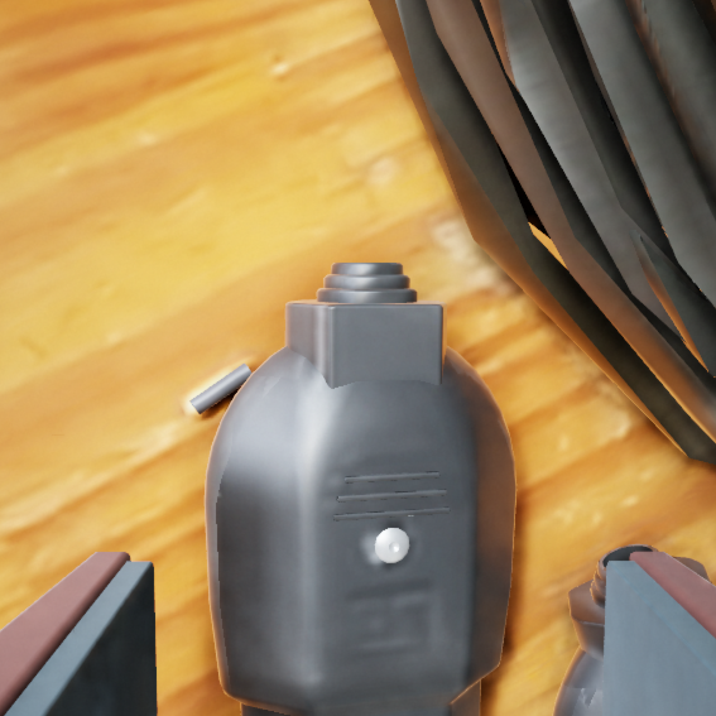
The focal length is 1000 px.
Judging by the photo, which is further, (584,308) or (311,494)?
(584,308)

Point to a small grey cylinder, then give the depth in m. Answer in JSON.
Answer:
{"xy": [205, 399], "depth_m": 0.141}

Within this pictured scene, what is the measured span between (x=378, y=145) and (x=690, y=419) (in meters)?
0.065

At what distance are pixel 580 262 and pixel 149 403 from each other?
6.3 centimetres

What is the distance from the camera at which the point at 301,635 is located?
0.126m

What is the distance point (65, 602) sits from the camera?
0.316 ft

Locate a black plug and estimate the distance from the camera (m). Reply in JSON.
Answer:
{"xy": [337, 424], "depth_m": 0.126}

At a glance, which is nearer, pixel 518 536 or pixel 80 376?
pixel 80 376

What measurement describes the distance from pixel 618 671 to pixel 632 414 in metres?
0.062

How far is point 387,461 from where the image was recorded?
0.127 meters

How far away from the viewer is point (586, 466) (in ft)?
0.535

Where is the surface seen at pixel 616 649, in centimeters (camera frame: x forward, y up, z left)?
(11.1, -3.3, -2.9)

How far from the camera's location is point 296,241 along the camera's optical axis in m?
0.146

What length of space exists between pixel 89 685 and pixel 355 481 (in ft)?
0.158

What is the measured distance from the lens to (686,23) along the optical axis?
107mm

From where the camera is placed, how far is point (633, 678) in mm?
105

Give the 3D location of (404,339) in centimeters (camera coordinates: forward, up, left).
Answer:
(12.9, 0.2, -0.6)

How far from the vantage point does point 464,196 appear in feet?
0.478
